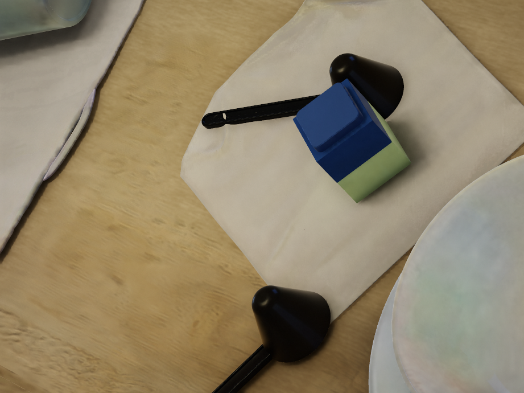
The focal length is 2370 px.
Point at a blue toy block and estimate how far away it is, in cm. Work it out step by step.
Position in the image: (353, 134)
Edge pixels: (316, 97), (364, 162)
Size in pixels = √((364 - 316)² + (162 - 97)²) = 81 px
Physical size ≈ 3.7 cm
Distance = focal length × physical size / size in pixels = 2370 × 3.7 / 81 = 108.3 cm
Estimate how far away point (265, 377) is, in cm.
108.2
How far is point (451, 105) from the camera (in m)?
1.107
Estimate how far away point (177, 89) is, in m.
1.213
